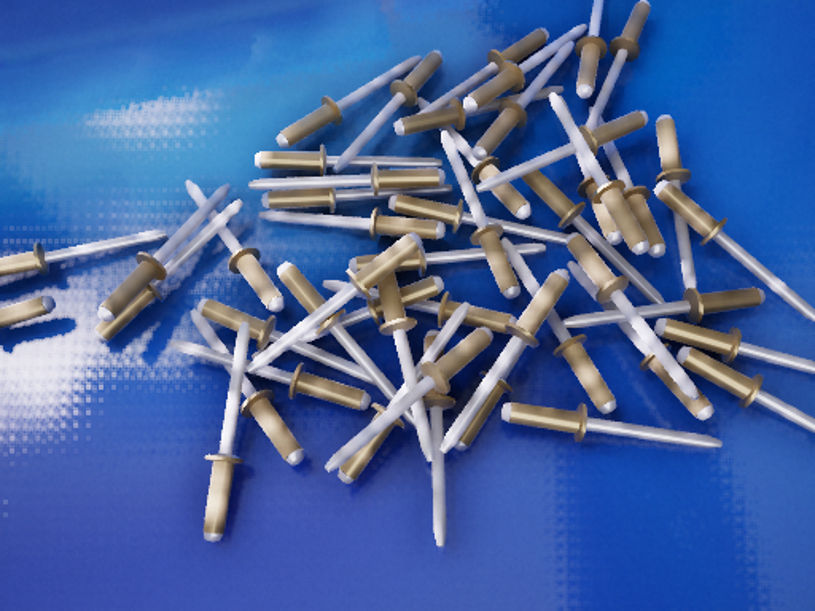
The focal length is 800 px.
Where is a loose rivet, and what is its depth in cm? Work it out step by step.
Pixel: (395, 206)
Edge pixels: (393, 211), (472, 217)
Size in pixels = √((472 - 393)² + (217 - 211)²) = 79 px
True size ≈ 1.7 cm
Depth = focal length × true size / size in pixels = 800 × 1.7 / 79 = 17.2 cm
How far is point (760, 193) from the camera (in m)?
0.176
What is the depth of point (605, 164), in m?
0.181
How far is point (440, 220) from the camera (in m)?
0.172
